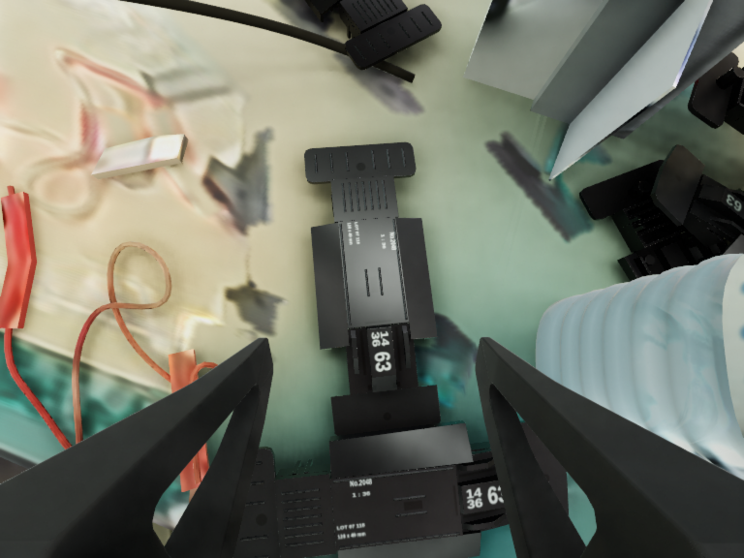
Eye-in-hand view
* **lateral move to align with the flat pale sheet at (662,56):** Right: 3.8 inches
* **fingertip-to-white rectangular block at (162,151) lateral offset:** Left: 3.9 inches
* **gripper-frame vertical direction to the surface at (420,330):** Down
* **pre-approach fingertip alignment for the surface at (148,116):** Left: 4.3 inches and up: 2.3 inches
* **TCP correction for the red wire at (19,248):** Left: 6.1 inches and up: 0.5 inches
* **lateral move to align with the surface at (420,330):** Right: 0.8 inches
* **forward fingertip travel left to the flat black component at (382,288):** 1.5 inches
